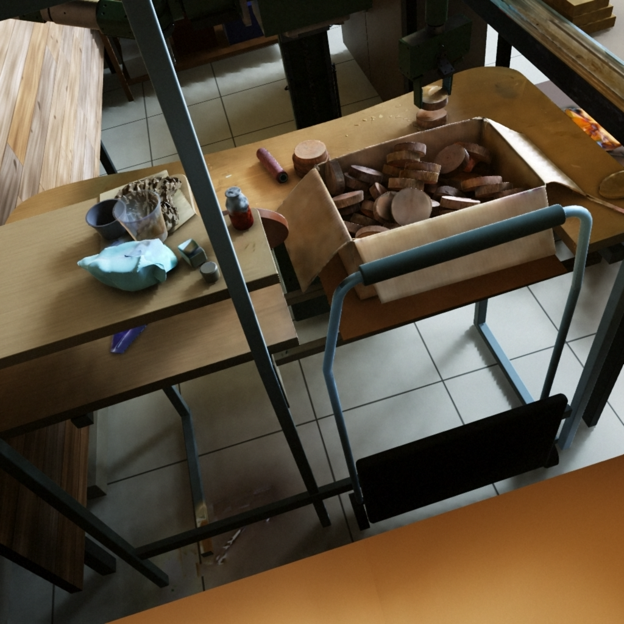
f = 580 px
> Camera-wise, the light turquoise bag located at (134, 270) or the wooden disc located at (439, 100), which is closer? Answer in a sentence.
Of the light turquoise bag located at (134, 270) and the wooden disc located at (439, 100), the camera is closer to the light turquoise bag.
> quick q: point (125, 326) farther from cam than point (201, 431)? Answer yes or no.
No
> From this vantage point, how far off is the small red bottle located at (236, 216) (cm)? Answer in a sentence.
The z-distance from the camera to the small red bottle located at (236, 216) is 94 centimeters.
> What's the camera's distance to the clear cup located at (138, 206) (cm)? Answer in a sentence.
The estimated depth of the clear cup located at (138, 206) from the camera is 97 centimeters.
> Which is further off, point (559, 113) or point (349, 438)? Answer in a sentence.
Comparing point (349, 438) and point (559, 113), the more distant object is point (349, 438).
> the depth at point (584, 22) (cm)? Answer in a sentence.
Along the camera's viewing axis, point (584, 22) is 126 centimeters out.
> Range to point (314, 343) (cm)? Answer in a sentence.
Point (314, 343) is at a depth of 112 centimeters.
